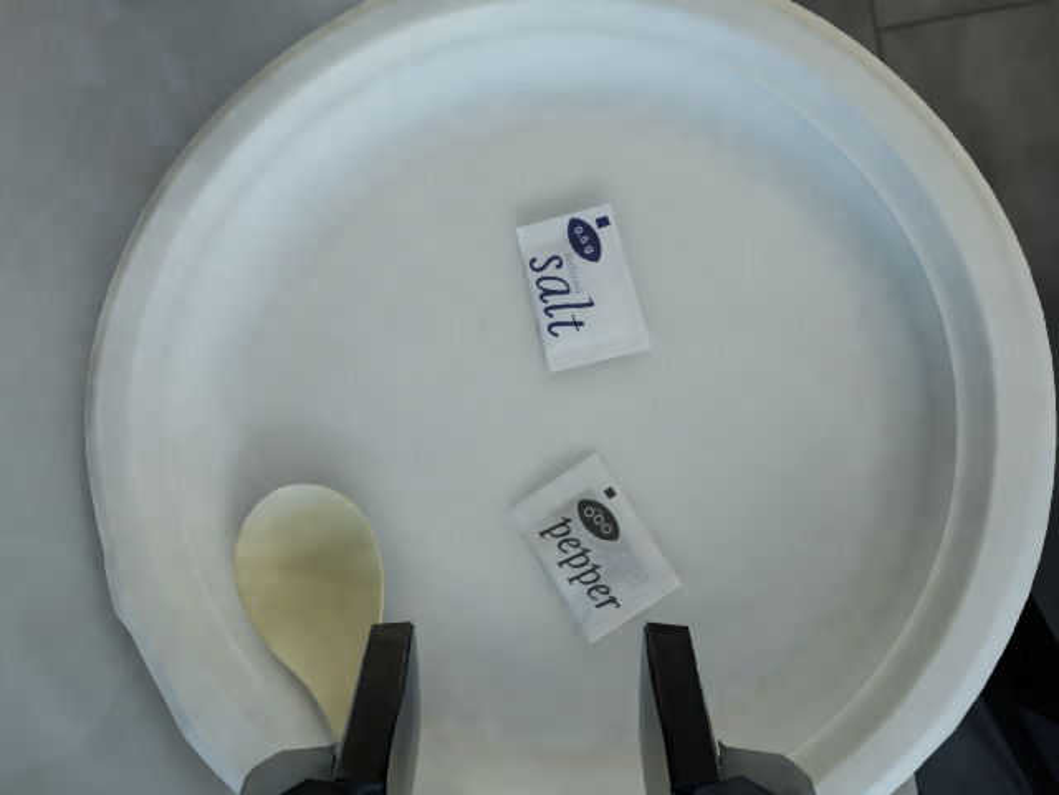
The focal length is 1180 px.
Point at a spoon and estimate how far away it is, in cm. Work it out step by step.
Location: (303, 544)
Opposite edges: (268, 645), (382, 565)
Size in the image = √((382 − 268)² + (645 − 565)²) = 139 px
True size ≈ 3.3 cm
Distance from the camera = focal length × true size / size in the image = 1180 × 3.3 / 139 = 28.0 cm
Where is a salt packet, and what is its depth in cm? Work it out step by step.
Location: (570, 274)
Opposite edges: (564, 215), (601, 360)
Size in the image = √((601 − 564)² + (360 − 215)²) = 150 px
True size ≈ 3.8 cm
Distance from the camera = focal length × true size / size in the image = 1180 × 3.8 / 150 = 29.9 cm
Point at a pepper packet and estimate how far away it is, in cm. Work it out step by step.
Location: (598, 558)
Opposite edges: (549, 482), (635, 614)
Size in the image = √((635 − 549)² + (614 − 482)²) = 158 px
True size ≈ 3.8 cm
Distance from the camera = focal length × true size / size in the image = 1180 × 3.8 / 158 = 28.4 cm
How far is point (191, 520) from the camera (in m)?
0.287
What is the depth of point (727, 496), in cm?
28.6
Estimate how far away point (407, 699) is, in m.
0.166
